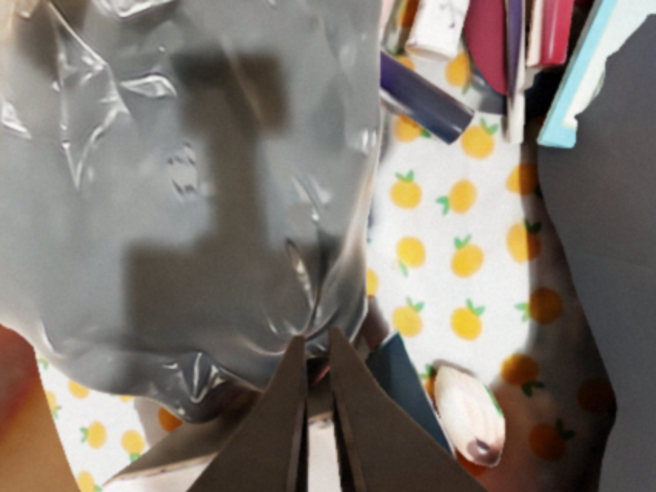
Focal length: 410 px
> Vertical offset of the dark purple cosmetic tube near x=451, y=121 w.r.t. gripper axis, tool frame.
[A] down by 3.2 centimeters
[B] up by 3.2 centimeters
B
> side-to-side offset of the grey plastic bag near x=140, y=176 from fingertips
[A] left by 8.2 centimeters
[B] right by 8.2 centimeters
A
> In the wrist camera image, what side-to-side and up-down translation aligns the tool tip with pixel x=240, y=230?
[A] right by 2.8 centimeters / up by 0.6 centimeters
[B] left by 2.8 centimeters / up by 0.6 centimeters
B
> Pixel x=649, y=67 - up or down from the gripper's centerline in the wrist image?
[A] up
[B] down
A
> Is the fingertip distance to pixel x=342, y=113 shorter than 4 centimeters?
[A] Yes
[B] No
B
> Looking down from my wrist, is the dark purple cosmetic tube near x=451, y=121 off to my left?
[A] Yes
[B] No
B
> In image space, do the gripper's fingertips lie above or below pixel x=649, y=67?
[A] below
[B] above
A
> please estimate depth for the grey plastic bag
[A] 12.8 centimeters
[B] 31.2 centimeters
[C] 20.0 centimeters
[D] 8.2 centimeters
C
